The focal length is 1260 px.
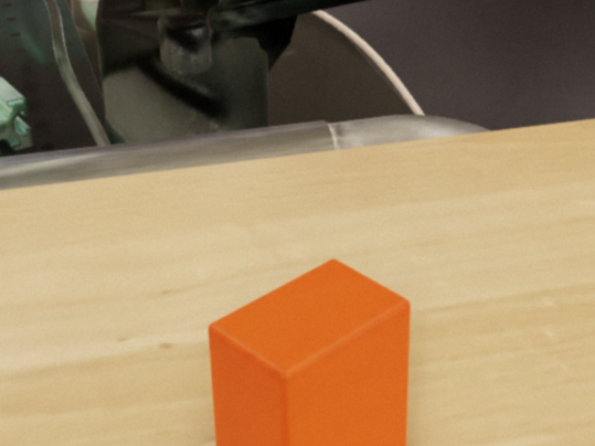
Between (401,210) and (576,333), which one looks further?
(401,210)

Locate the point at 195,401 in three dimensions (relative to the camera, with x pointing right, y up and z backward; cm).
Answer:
(-1.9, -3.3, -23.6)

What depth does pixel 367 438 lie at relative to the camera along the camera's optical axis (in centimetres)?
20.3

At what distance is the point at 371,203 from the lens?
29.8cm

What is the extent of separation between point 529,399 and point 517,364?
0.011 metres

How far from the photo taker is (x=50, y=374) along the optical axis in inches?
9.61

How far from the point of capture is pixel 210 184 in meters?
0.307

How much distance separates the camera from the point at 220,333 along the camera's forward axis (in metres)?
0.192

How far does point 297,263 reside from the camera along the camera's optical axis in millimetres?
276

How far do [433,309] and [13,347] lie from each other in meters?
0.084

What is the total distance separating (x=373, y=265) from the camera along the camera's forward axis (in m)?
0.275

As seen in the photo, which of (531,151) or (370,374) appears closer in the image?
(370,374)

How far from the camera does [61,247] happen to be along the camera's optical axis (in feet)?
0.930

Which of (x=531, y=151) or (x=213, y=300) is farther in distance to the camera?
(x=531, y=151)

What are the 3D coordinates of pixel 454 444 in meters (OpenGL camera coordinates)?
(0.028, -0.040, -0.224)

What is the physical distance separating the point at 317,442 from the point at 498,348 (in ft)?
0.217

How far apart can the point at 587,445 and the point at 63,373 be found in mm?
99
